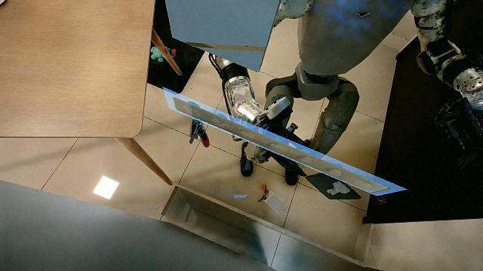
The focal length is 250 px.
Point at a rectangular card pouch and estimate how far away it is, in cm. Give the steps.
Position in the image: (275, 201)
Edges: (267, 195), (282, 209)
Size in pixels = sqrt((282 - 267)**2 + (209 - 195)**2) = 21 px
True size ~ 11.2 cm
Distance = focal length * true size / size in pixels = 250 * 11.2 / 21 = 133.3 cm
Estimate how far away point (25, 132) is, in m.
0.625
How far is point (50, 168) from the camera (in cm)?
132.0
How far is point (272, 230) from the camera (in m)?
1.335
